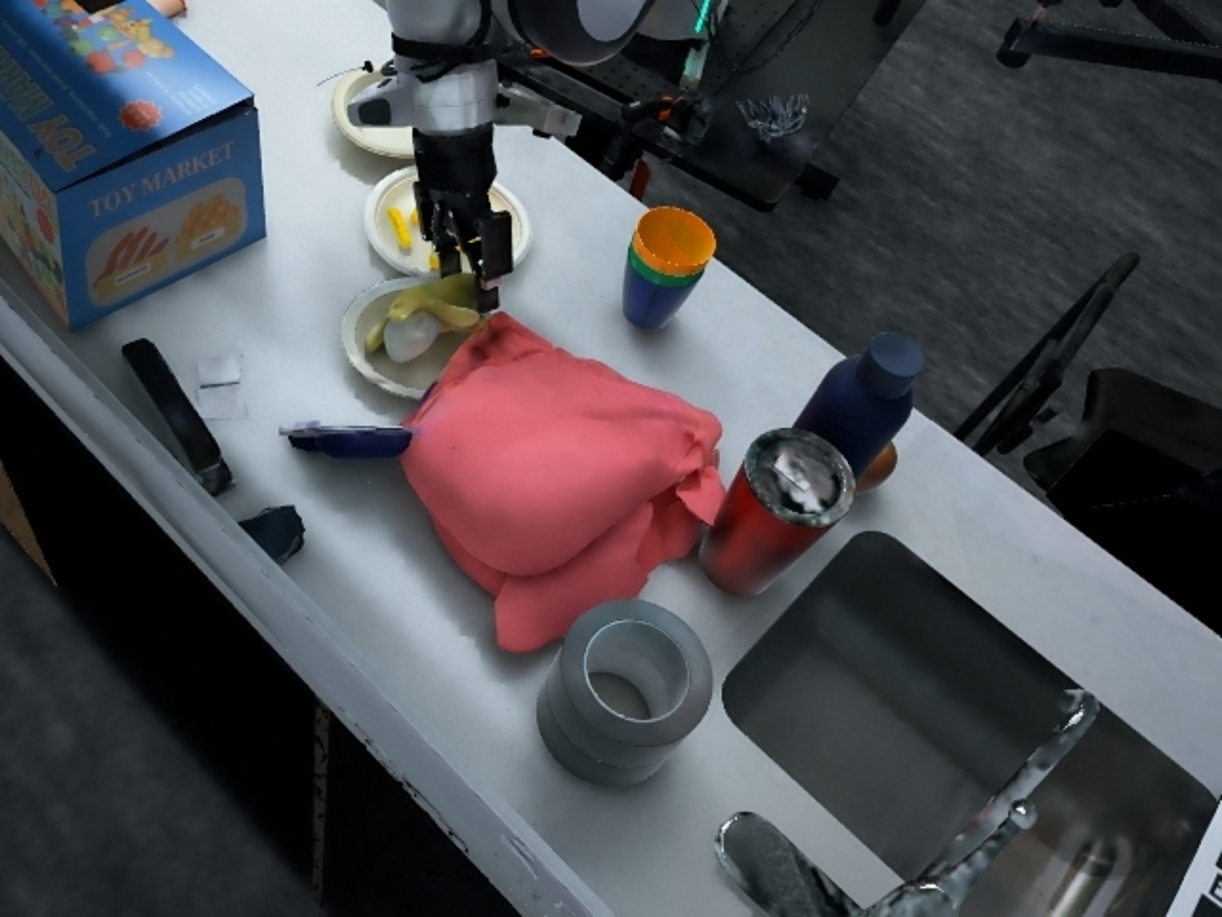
Query: Tell me how far into the scene the play food set box at [163, 176] sits, measured from the camera.
(a) 535 mm
(b) 1611 mm
(c) 928 mm
(d) 308 mm
Result: c
Query: Is the dark blue cup at [642, 306] nearer to the camera than the hollow grey cylinder at [682, 682], or the other way round?
(a) the dark blue cup
(b) the hollow grey cylinder
Result: b
Query: If I'm looking through this camera, how far away is the orange cup at [680, 255]?
(a) 1067 mm
(b) 373 mm
(c) 631 mm
(d) 221 mm
Result: a
Query: Would you say the hollow grey cylinder at [682, 682] is wider than 50 mm?
(a) No
(b) Yes
Result: b
Query: I need the width of the orange cup at [680, 255].
(a) 55 mm
(b) 112 mm
(c) 79 mm
Result: c
